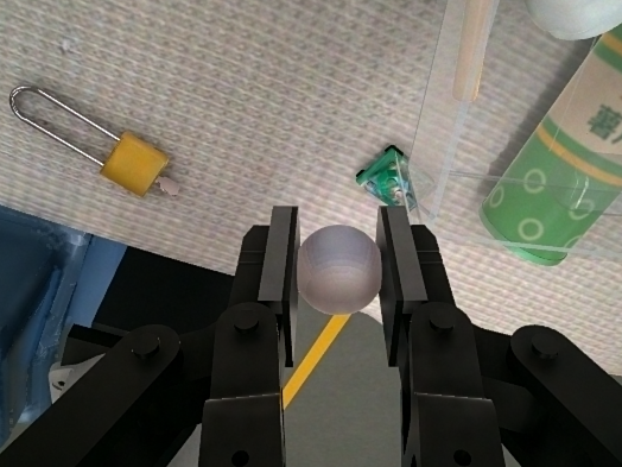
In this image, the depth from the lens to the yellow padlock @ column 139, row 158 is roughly 0.363 m.
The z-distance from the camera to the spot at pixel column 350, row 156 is 0.373 m.
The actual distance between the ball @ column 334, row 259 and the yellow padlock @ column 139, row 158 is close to 0.273 m.
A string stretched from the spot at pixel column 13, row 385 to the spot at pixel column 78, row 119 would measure 0.344 m.
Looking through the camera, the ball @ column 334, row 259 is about 0.127 m away.
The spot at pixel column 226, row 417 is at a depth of 0.082 m.
